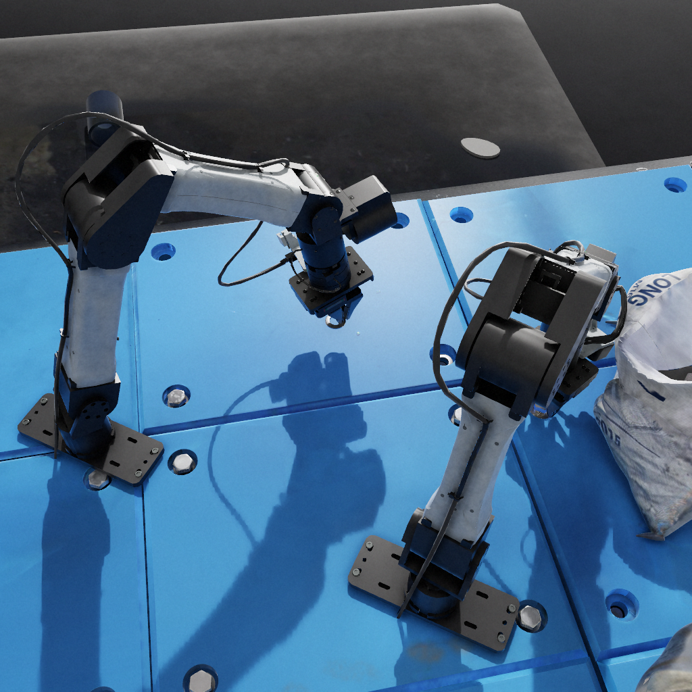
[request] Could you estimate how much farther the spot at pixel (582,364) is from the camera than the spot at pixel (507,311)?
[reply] By about 0.34 m.
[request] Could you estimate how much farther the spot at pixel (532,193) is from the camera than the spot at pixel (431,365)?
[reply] By about 0.23 m.
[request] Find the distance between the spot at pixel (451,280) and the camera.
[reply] 1.32 m or so.
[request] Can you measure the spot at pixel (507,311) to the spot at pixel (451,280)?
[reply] About 0.59 m apart.
